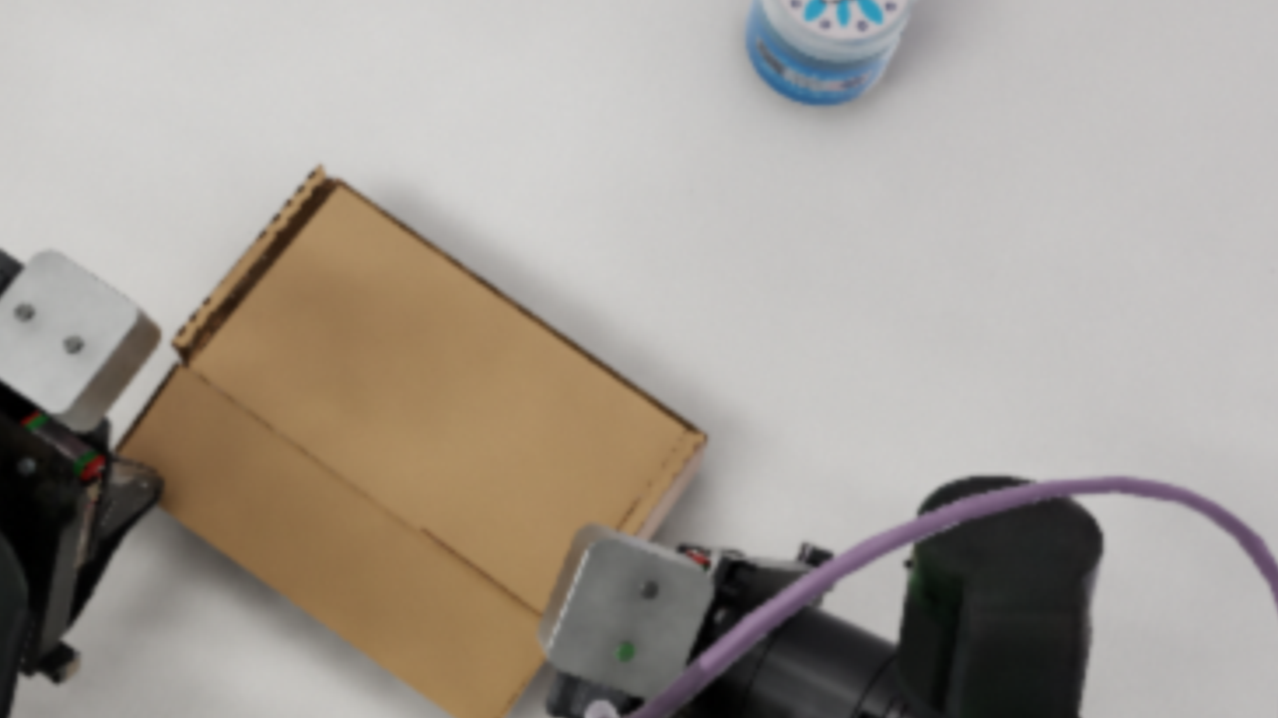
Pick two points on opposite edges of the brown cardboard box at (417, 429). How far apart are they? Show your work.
Physical size ~ 14.1 cm
Edge pixels: (294, 603), (512, 298)
Size in the image = sqrt((512 - 294)**2 + (603 - 298)**2) = 375 px
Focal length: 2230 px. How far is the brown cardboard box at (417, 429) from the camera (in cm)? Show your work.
Depth = focal length * physical size / size in the image = 2230 * 14.1 / 375 = 83.8 cm
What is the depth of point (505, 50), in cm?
96.0
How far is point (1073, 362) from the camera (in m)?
0.951
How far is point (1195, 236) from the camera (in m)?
0.978
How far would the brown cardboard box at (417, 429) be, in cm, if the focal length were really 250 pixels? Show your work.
Depth = focal length * physical size / size in the image = 250 * 14.1 / 375 = 9.4 cm
